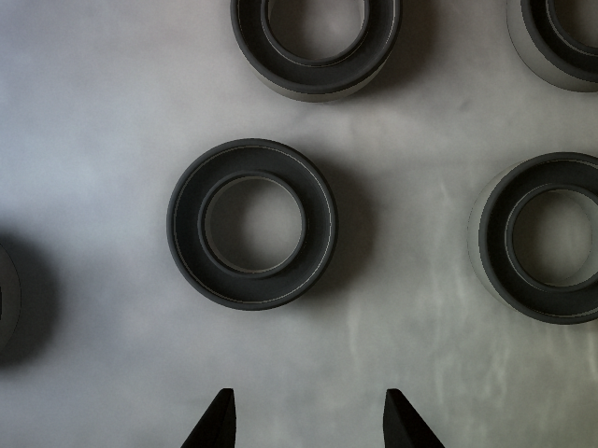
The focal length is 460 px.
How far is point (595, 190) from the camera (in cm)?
19.9
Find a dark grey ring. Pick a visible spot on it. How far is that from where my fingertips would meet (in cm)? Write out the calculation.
Where the fingertips would meet: pixel (309, 403), depth ≈ 12.1 cm
Dark grey ring: pixel (488, 223), depth ≈ 19.3 cm
Ahead = object depth - fingertip depth = 19.3 - 12.1 = 7.2 cm
Right of the fingertips ≈ 7.7 cm
Down from the fingertips ≈ -4.8 cm
Distance = √(ahead² + right² + down²) = √(7.2² + 7.7² + (-4.8)²) = 11.6 cm
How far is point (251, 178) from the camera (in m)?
0.208
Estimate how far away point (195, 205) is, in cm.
20.0
